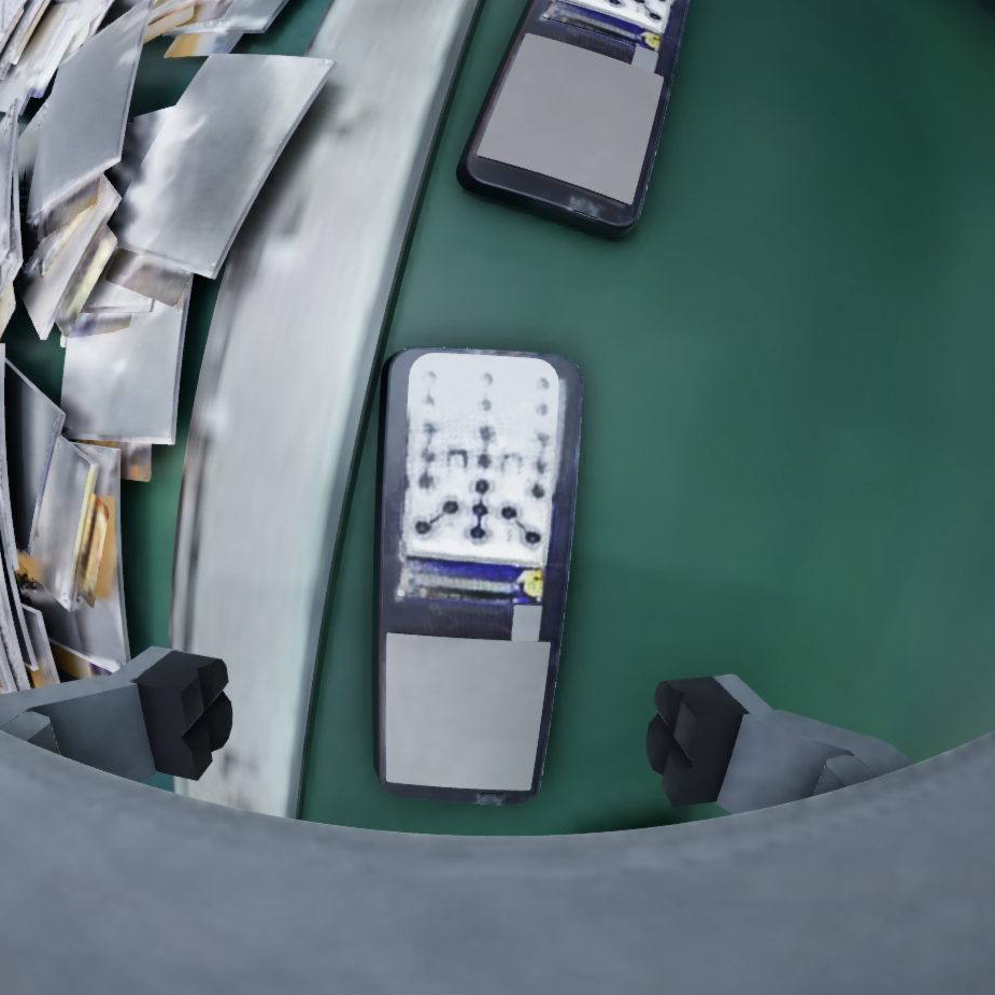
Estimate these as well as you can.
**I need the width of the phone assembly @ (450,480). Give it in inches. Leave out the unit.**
2.0

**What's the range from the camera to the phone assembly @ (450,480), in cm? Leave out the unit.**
12.6

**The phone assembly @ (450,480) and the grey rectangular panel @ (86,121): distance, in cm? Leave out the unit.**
15.7

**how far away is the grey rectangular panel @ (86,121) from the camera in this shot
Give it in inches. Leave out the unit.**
4.0

